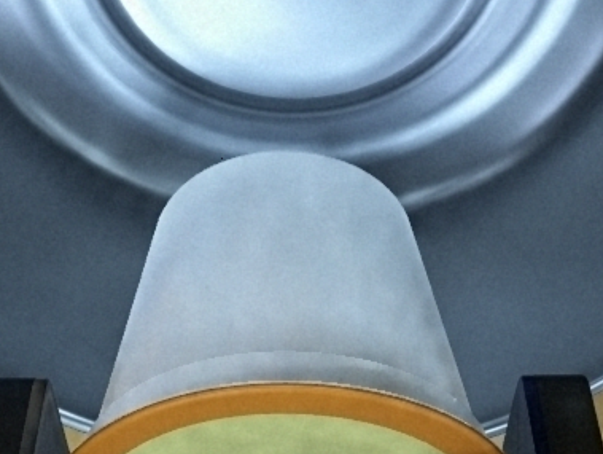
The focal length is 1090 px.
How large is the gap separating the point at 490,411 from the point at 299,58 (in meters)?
0.07

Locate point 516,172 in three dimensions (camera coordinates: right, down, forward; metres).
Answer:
(0.037, -0.009, 0.191)

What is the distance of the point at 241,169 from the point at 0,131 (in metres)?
0.06

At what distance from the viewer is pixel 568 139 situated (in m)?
0.18

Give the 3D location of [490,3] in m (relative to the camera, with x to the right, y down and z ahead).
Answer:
(0.030, -0.036, 0.176)

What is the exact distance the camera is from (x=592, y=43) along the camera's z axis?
178 mm

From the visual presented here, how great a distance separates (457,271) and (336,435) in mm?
86

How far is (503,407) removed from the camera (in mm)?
165

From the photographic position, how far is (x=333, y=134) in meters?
0.20

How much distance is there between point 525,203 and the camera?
0.19m

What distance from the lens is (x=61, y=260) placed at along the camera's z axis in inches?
7.02

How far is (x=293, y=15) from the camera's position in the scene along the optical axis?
178 millimetres

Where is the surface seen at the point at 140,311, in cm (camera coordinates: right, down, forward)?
(-1.8, 1.0, 12.4)

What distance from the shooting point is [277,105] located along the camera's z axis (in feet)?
0.62

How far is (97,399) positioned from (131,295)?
0.02 m

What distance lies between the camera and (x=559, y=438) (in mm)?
106

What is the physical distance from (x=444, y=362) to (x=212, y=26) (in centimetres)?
8.3

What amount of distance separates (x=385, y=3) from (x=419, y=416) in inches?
3.57

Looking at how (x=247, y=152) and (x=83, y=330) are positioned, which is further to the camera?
(x=247, y=152)
